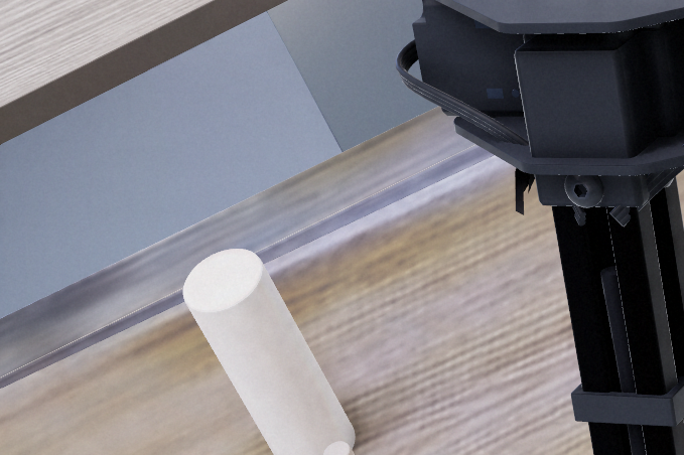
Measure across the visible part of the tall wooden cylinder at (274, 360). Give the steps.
Physical size ≈ 2.9 cm
Edge pixels: (232, 384), (306, 343)
Apparent size = √((306 − 232)² + (384 − 343)²) = 85 px
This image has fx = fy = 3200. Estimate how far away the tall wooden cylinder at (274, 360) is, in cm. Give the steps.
Distance = focal length × physical size / apparent size = 3200 × 2.9 / 85 = 109.2 cm
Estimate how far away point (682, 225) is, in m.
0.690
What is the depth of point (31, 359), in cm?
123.3
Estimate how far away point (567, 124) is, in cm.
66.6
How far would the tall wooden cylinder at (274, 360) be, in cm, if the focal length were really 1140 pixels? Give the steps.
Distance = focal length × physical size / apparent size = 1140 × 2.9 / 85 = 38.9 cm
